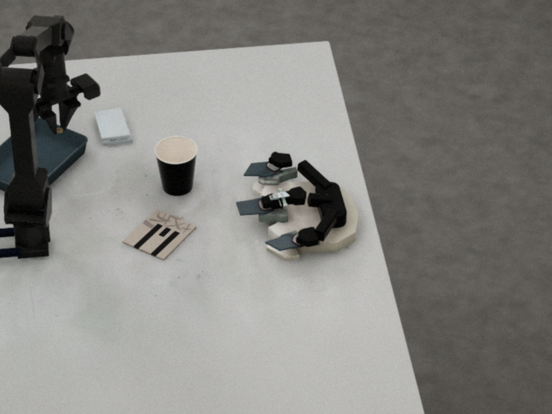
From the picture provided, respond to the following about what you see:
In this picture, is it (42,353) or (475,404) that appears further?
(475,404)

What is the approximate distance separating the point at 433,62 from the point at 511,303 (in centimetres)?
102.1

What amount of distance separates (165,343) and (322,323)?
30.0 centimetres

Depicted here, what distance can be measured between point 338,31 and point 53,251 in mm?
2014

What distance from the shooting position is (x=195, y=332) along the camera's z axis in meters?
3.242

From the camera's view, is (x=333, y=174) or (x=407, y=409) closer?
(x=407, y=409)

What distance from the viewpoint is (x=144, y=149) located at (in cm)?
364.9

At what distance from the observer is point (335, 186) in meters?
3.474

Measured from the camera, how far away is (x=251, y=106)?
3.759 meters

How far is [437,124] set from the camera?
16.021 ft

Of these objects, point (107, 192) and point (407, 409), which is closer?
point (407, 409)

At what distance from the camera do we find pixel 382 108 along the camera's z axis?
493.9 centimetres

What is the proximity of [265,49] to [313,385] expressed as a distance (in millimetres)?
1037

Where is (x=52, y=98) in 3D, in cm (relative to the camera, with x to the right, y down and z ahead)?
(-45.2, -22.1, 347.6)

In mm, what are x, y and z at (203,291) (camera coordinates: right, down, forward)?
(-141, 163, 3325)

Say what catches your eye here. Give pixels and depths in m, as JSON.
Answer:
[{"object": "flat beige square", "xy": [168, 230], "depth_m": 3.449}, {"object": "black paper cup", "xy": [182, 166], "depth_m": 3.473}]

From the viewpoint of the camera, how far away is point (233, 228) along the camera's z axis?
11.354 ft

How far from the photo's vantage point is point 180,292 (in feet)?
10.904
